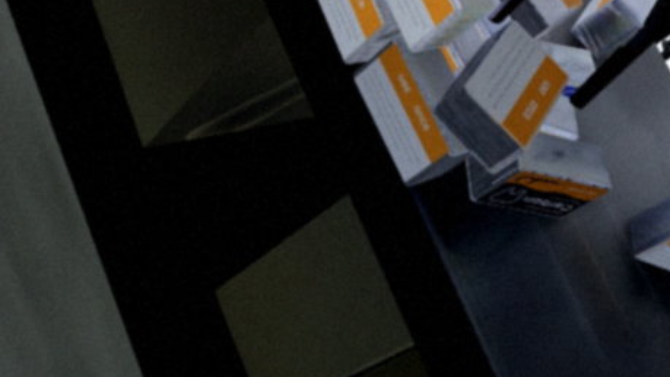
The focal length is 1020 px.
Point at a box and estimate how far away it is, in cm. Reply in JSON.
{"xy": [510, 88], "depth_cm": 64.6}
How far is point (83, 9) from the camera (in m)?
1.059
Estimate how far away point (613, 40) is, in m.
0.858
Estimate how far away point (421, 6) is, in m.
0.644
